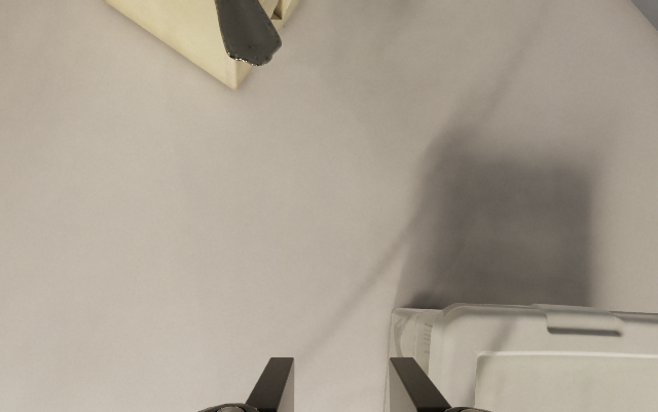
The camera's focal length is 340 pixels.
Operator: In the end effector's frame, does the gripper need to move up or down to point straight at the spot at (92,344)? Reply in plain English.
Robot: Shift down.
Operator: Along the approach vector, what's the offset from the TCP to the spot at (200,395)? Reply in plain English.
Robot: Close to 17.8 centimetres.
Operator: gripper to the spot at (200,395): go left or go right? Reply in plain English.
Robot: Left, no doubt.
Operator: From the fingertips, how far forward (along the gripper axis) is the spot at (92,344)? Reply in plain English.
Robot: Roughly 15.6 centimetres ahead of the tips.
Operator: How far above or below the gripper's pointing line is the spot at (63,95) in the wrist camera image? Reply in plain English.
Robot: Around 15.6 centimetres up, I think.
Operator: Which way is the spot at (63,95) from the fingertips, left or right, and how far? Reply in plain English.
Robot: Roughly 20.6 centimetres to the left.
